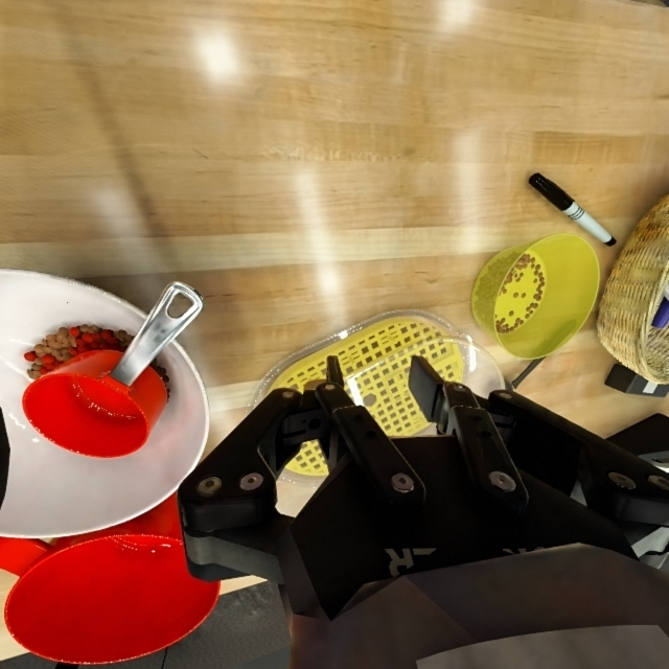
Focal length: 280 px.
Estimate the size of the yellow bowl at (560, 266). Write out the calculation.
Physical span ≈ 12.0 cm
Edges: (491, 338), (587, 242)
Span in pixels = √((587 − 491)² + (338 − 242)²) = 136 px
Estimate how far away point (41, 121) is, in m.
0.176
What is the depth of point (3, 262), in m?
0.192
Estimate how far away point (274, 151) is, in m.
0.211
